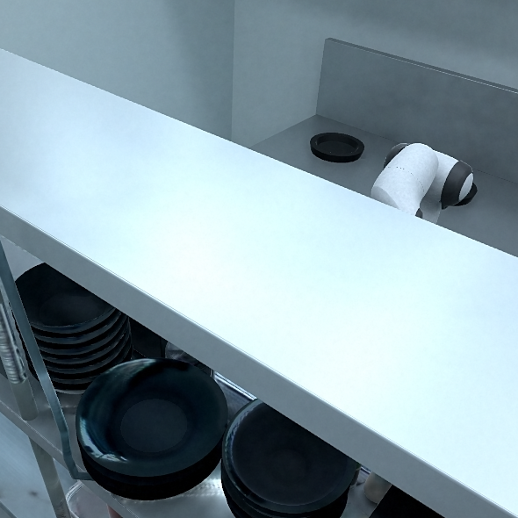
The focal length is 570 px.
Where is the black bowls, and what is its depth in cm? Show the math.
Position in the image: (190, 414)
Endpoints: (75, 417), (228, 417)
Span in pixels = 228 - 75 = 153 px
True span ≈ 20.8 cm
Distance from the camera = focal length × true span / span in pixels = 570 × 20.8 / 153 = 77.5 cm
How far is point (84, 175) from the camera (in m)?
0.600
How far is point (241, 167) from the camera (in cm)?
63.4
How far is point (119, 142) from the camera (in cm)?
66.2
